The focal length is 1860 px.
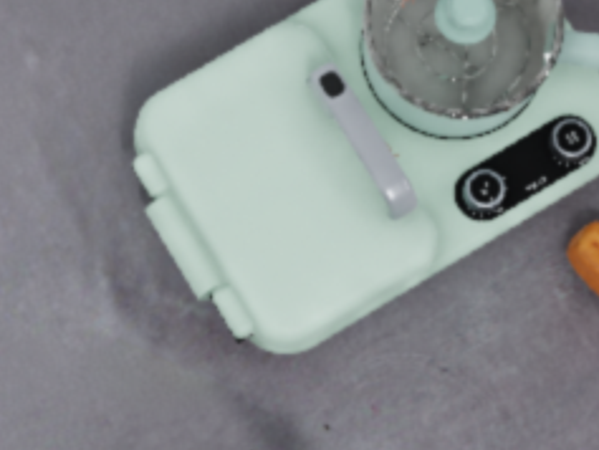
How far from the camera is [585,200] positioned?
63.77 inches

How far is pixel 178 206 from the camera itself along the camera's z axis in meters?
1.54

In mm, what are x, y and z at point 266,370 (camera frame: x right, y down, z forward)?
(-28, 124, 1592)

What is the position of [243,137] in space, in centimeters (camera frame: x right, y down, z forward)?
(-4.6, -7.2, 153.5)

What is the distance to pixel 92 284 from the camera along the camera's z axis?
1603mm

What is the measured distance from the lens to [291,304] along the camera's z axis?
4.963 ft

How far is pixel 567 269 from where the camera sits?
63.37 inches

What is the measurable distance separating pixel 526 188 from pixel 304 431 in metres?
0.28

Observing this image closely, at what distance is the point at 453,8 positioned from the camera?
145.3 cm

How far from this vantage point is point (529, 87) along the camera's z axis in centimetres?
148.3

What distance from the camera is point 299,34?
1.55m

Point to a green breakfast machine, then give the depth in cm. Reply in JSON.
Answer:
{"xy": [324, 180], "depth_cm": 153.0}

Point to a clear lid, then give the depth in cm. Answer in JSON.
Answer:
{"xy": [430, 44], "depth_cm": 148.0}
